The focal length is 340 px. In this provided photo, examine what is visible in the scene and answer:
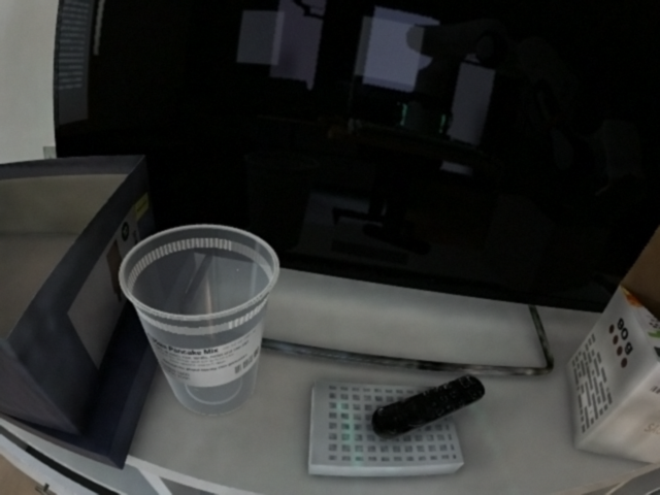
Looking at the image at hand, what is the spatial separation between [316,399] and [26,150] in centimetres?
84.2

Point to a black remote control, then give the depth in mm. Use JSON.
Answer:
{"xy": [385, 421], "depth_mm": 245}

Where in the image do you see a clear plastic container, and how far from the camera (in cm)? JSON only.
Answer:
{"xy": [204, 293], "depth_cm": 29.8}

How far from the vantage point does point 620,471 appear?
21.3 cm

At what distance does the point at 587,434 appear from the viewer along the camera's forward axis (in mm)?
241

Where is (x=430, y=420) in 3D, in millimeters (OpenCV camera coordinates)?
(84, 145, 249)

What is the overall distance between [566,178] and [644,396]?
0.259 metres

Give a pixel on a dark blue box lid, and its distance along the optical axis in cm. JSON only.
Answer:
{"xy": [132, 345], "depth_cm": 26.4}

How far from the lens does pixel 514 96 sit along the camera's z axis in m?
0.295

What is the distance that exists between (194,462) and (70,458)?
31.5 cm

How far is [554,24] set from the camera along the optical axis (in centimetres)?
25.0

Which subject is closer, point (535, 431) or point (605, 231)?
point (535, 431)

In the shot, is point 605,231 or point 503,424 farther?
point 605,231

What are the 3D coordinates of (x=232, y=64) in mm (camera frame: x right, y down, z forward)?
(-100, -187, 301)

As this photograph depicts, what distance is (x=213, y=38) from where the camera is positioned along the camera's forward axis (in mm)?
288

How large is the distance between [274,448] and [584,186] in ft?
1.455

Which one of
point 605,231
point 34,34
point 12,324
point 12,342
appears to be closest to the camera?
point 12,342

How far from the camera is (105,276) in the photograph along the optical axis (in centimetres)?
24.7

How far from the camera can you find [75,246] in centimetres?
19.5

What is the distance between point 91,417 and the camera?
0.198 metres
